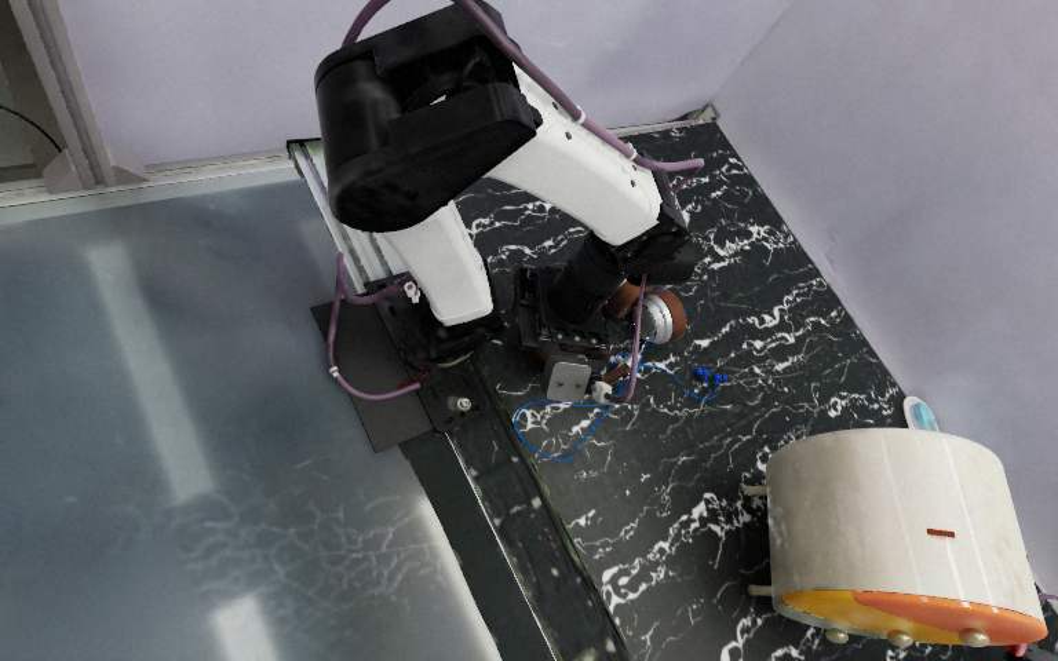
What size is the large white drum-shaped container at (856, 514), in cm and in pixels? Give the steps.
Physical size ≈ 22.3 cm
Edges: (896, 428), (896, 645)
Apparent size = 645 - 428 = 217 px
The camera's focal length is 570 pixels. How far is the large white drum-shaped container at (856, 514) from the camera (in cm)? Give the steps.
Depth = focal length * physical size / apparent size = 570 * 22.3 / 217 = 58.6 cm
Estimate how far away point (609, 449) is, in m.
0.716
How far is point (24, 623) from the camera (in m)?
0.446
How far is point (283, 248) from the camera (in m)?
0.663
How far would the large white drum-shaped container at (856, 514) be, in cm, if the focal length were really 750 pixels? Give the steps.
Depth = focal length * physical size / apparent size = 750 * 22.3 / 217 = 77.1 cm
